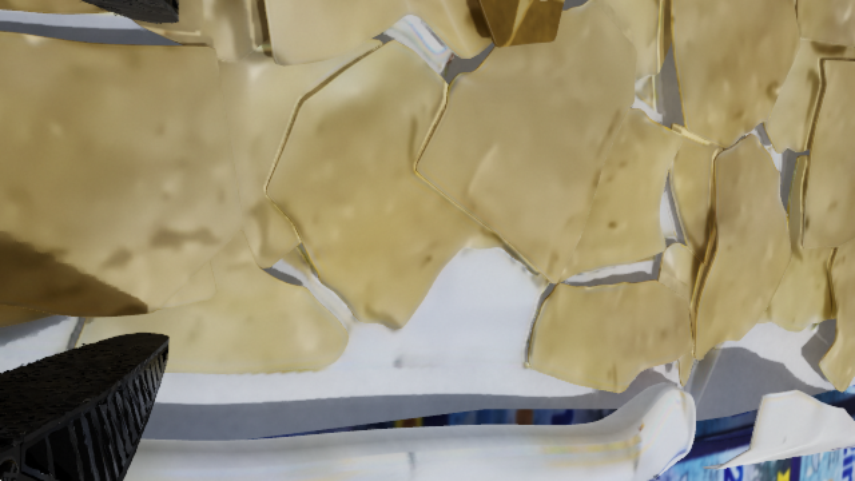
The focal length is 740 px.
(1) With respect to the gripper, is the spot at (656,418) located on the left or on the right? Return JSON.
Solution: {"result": "right"}
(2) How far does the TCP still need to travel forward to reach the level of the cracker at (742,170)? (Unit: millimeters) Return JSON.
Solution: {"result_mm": 175}
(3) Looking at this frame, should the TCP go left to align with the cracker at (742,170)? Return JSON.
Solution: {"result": false}
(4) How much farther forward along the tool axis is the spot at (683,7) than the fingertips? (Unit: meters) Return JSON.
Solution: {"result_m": 0.140}
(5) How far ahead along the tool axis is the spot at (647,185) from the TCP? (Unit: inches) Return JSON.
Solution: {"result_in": 5.3}
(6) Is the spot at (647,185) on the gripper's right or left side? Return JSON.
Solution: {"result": "right"}
